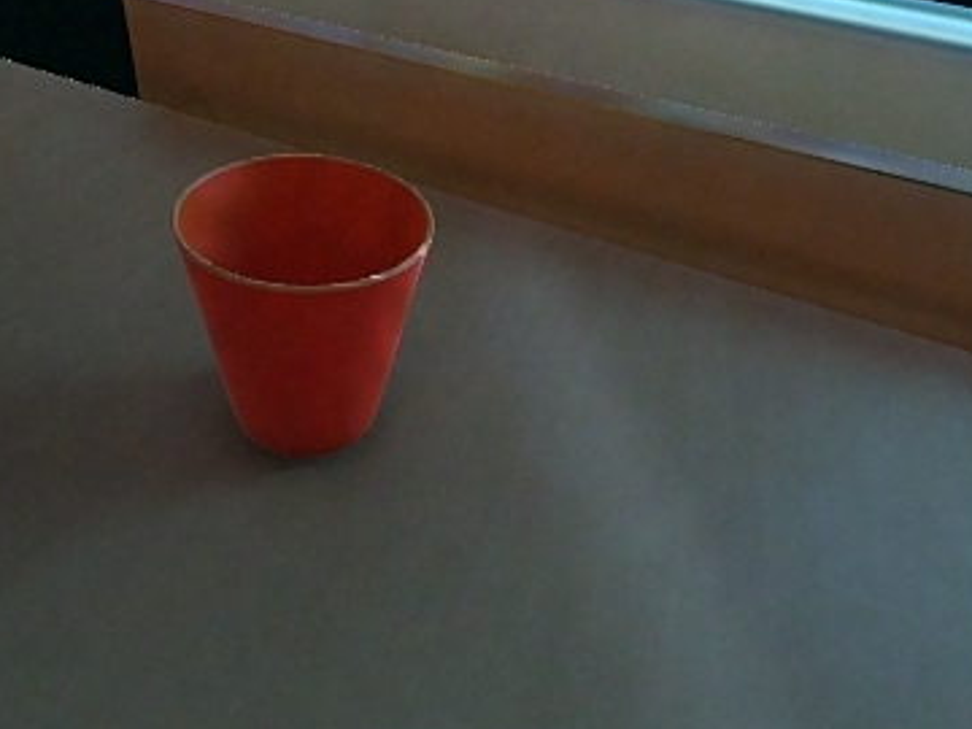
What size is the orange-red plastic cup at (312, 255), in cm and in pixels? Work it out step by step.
Real size ≈ 9.7 cm
Opposite edges: (277, 154), (370, 423)
Size in pixels = √((370 − 277)² + (423 − 154)²) = 285 px
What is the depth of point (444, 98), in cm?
36.4
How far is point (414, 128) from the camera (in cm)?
38.2
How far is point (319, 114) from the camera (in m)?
0.40
